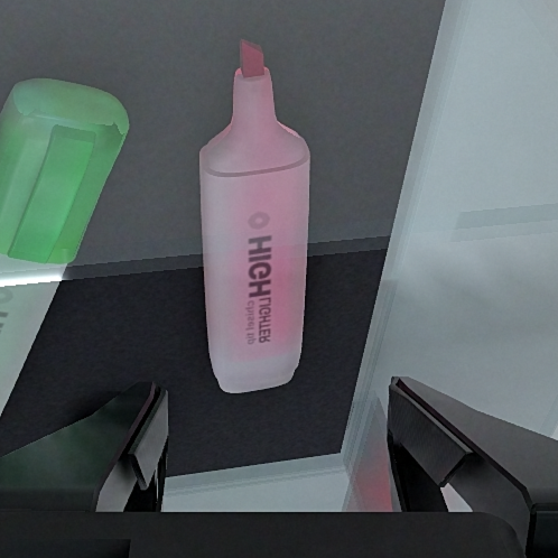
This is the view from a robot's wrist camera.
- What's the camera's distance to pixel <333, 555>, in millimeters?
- 115 mm
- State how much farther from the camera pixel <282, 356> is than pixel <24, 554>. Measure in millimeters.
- 147 mm
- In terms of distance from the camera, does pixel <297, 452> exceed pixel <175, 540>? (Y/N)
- Y
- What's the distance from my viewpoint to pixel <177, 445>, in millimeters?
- 306 mm
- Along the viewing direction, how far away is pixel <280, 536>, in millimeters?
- 118 mm
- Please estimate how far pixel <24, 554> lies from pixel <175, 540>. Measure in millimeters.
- 18 mm
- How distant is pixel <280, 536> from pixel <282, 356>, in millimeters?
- 146 mm
